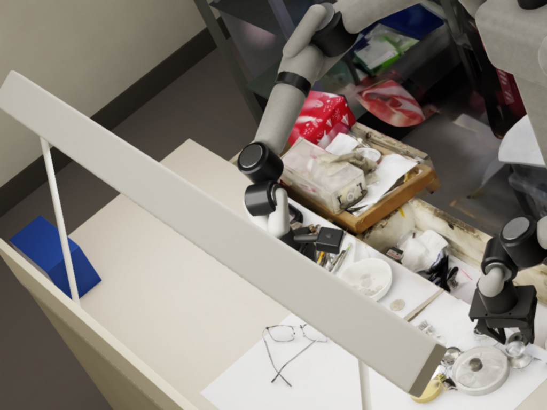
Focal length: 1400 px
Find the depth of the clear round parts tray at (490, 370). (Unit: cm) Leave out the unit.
228

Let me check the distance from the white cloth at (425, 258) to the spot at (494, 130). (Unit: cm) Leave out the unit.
96

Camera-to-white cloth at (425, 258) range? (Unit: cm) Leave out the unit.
278

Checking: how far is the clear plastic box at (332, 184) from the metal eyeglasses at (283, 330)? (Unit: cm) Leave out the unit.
41

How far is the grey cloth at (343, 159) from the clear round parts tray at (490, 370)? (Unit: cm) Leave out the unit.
71

